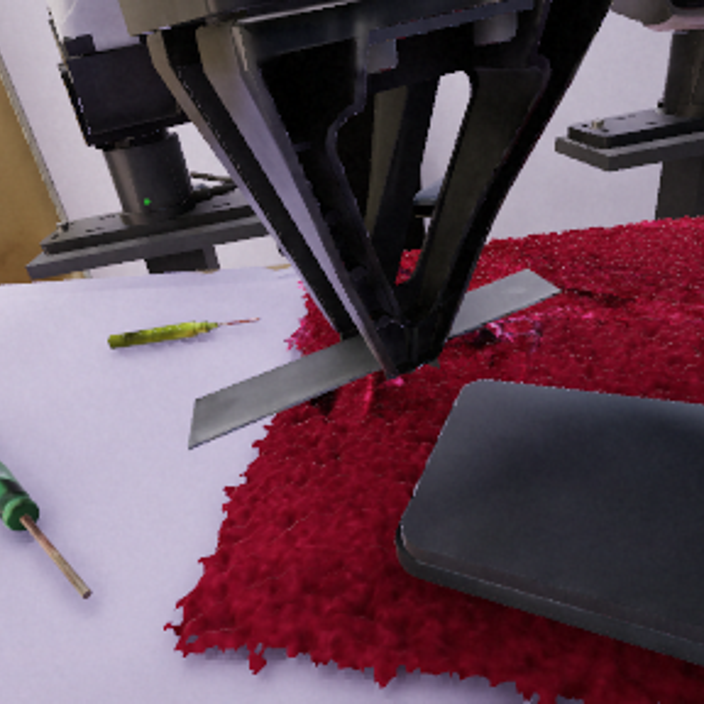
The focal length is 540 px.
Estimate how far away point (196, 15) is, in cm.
6.7
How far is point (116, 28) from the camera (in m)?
0.35
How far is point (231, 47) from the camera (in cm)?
6.5
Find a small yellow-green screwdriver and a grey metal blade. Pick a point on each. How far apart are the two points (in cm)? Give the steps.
Small yellow-green screwdriver: pixel (187, 331), depth ≈ 28.2 cm
Grey metal blade: pixel (316, 375), depth ≈ 12.4 cm
Gap in the image plane ≈ 6.9 cm
Depth gap = 28.2 - 12.4 = 15.8 cm
Distance = √(gap in the image plane² + depth gap²) = √(6.9² + 15.8²) = 17.2 cm
